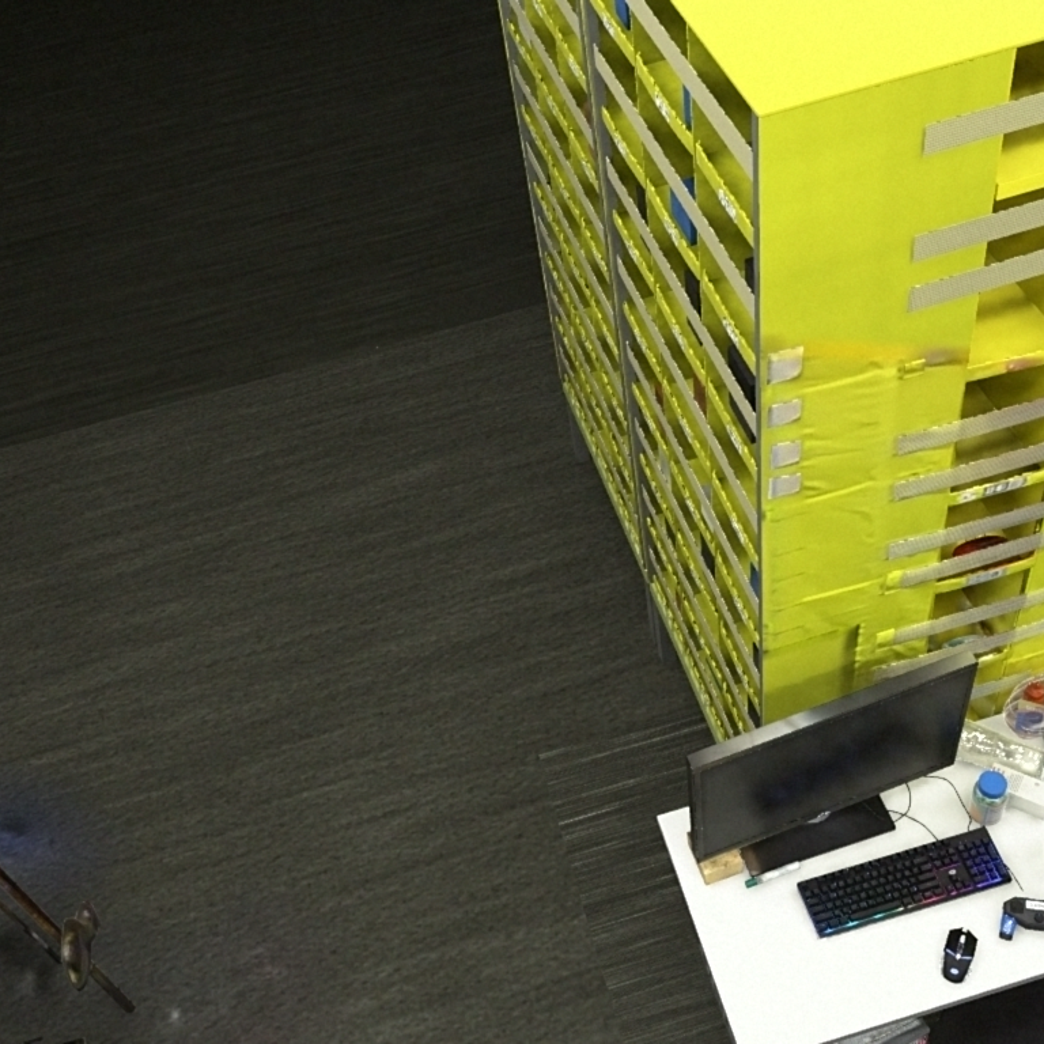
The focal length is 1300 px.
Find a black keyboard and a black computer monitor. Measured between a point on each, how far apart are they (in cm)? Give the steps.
Black keyboard: pixel (895, 895), depth ≈ 279.4 cm
Black computer monitor: pixel (812, 766), depth ≈ 266.1 cm
Difference across the image ≈ 36.5 cm
Depth difference = 279.4 − 266.1 = 13.3 cm
Straight-line distance = √(difference across the image² + depth difference²) = √(36.5² + 13.3²) = 38.8 cm
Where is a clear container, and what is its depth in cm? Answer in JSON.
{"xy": [1025, 715], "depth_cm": 295.7}
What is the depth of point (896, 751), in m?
2.745
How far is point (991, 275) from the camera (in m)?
2.064
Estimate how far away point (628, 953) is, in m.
3.574
